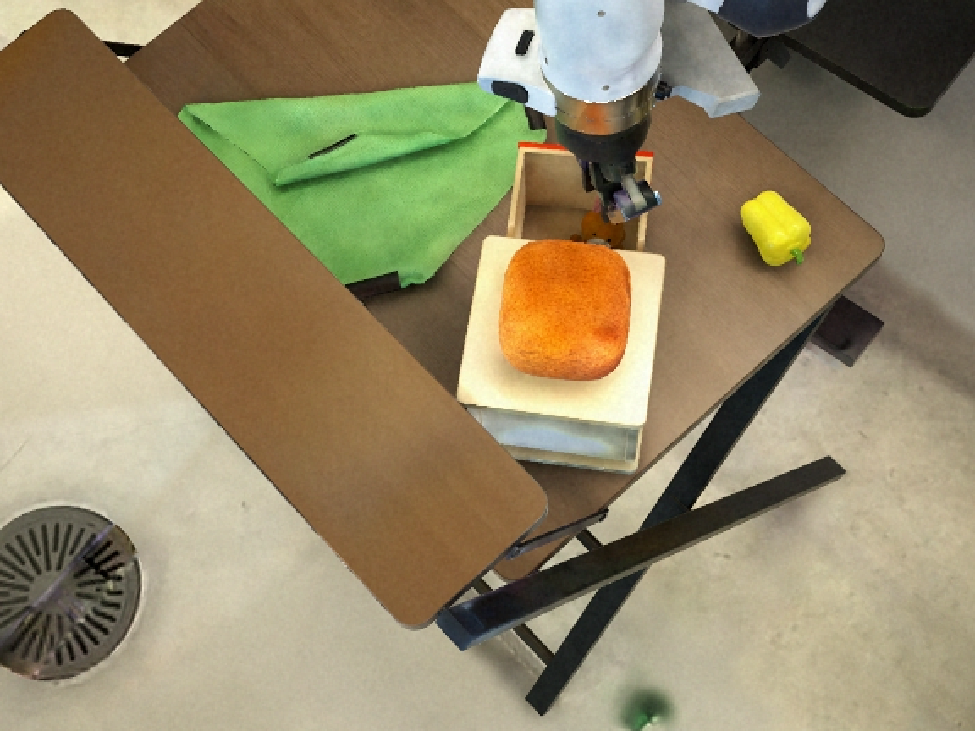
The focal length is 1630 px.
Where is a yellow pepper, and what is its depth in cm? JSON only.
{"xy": [791, 229], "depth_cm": 137.9}
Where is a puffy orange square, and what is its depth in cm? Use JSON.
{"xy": [547, 288], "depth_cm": 123.6}
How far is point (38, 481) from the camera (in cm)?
217.2
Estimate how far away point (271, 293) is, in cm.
131.2
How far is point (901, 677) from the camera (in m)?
1.975
